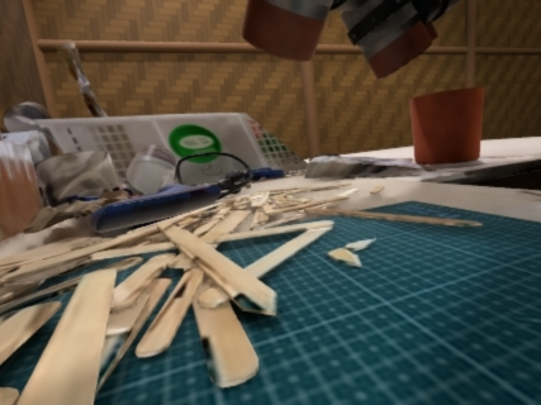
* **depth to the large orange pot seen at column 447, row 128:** 450 mm.
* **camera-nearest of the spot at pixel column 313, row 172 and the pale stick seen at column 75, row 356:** The pale stick seen at column 75, row 356.
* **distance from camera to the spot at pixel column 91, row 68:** 1255 mm.
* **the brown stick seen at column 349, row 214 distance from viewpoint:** 195 mm.
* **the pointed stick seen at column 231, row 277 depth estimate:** 106 mm.
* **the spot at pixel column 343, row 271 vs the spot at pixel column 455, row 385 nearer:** The spot at pixel column 455, row 385.
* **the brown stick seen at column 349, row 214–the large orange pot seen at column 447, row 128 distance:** 359 mm.
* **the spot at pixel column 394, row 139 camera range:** 1758 mm.
